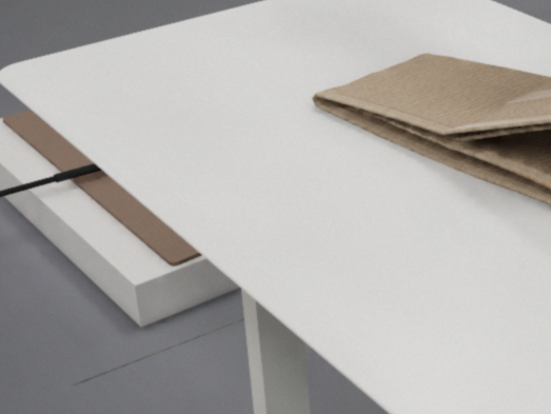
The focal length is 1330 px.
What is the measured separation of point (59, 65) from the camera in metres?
1.588

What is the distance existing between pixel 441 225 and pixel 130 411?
1230mm

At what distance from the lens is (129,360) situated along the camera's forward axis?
7.962 feet

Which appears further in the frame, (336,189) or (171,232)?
(171,232)

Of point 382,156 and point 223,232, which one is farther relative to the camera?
point 382,156

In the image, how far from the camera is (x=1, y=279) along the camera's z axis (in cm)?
271.8

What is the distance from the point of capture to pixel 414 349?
101.1cm

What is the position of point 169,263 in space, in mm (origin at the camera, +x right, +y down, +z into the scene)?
(-198, 106, 2521)

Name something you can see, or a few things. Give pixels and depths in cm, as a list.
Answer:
- white box (76,217): 272.0 cm

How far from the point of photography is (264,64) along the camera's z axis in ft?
5.074

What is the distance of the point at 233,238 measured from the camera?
1186 millimetres

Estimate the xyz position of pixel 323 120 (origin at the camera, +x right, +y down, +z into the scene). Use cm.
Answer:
(5.1, -9.1, 139.6)

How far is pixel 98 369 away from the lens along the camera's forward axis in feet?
7.915

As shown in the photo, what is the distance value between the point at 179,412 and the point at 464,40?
38.29 inches

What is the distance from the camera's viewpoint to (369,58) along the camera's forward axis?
154.1 cm

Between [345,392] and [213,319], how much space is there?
0.350 meters

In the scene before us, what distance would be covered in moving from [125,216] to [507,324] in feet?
5.660

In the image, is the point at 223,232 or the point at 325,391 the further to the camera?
the point at 325,391
